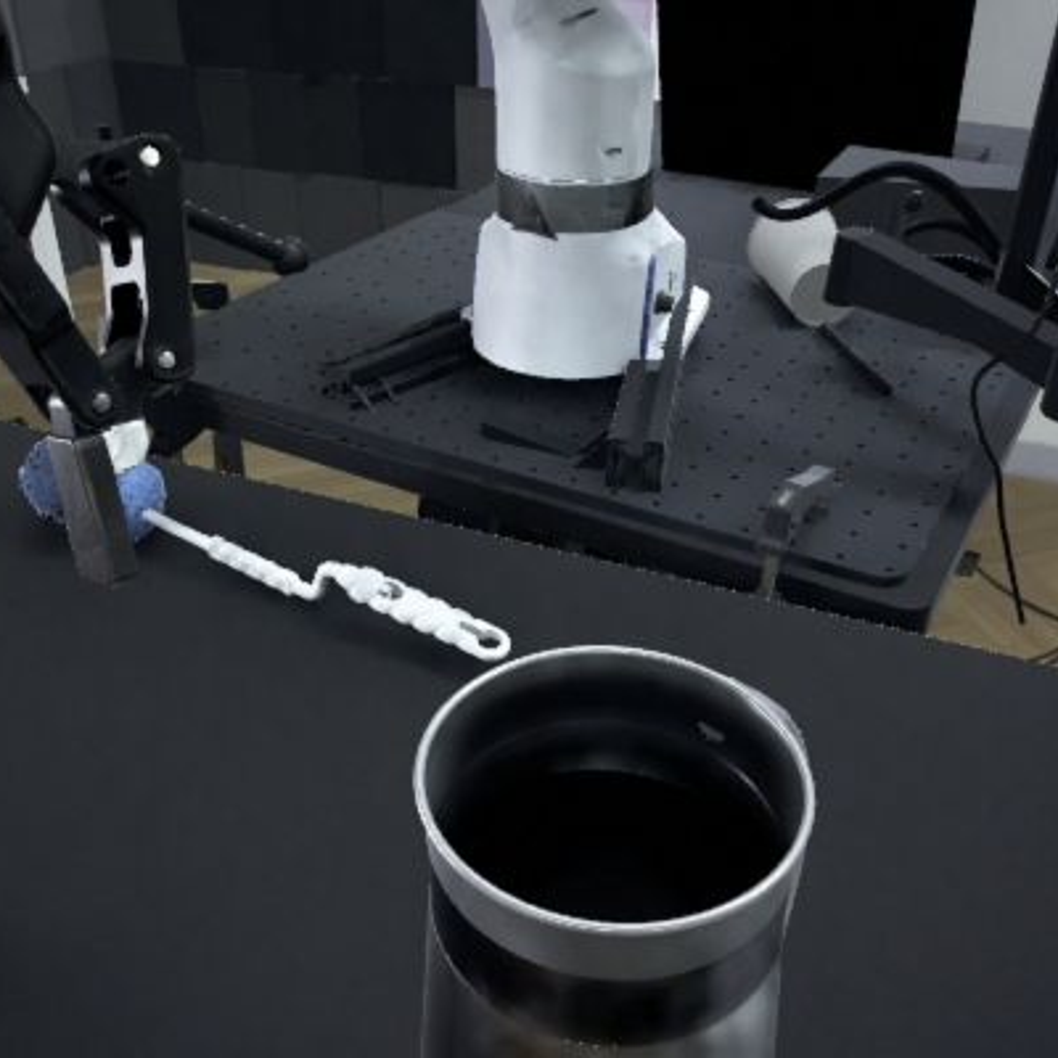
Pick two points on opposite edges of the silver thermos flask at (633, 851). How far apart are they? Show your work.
Physical span ≈ 7.2 cm
Edges: (429, 851), (804, 851)
Span in the image = 804 − 429 = 375 px
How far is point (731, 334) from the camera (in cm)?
101.4
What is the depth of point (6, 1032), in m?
0.452
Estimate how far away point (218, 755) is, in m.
0.580
